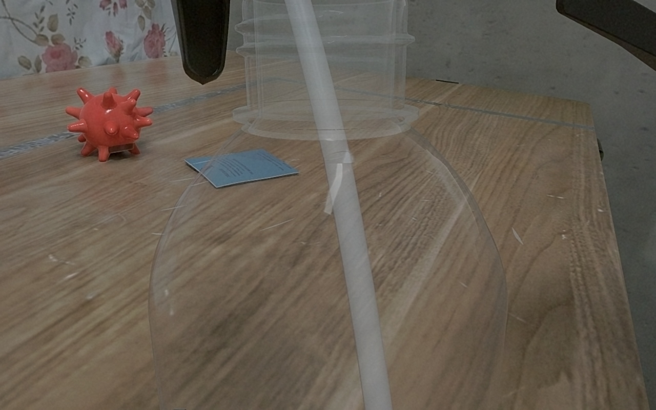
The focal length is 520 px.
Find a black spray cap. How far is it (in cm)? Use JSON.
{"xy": [201, 39], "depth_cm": 12.9}
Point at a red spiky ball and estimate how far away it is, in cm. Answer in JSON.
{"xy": [109, 109], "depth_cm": 42.2}
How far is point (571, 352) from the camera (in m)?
0.246
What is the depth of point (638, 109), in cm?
87.1
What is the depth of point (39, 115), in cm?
54.7
